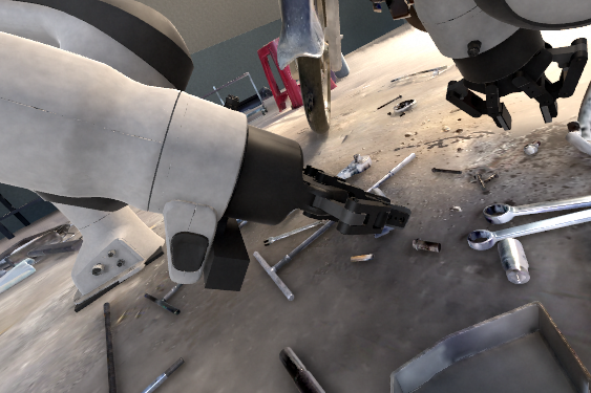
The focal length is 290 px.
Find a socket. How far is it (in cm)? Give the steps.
Pixel: (515, 267)
Opposite edges: (506, 239), (521, 283)
Apparent size = √((521 − 506)² + (283 − 239)²) = 46 px
Real size ≈ 4.4 cm
Distance from the camera = focal length × real size ÷ apparent size = 290 × 4.4 ÷ 46 = 27.7 cm
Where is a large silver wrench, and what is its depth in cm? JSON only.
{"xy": [576, 216], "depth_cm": 29.0}
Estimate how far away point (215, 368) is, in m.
0.331
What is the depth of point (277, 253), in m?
0.486
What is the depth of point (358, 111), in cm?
110.6
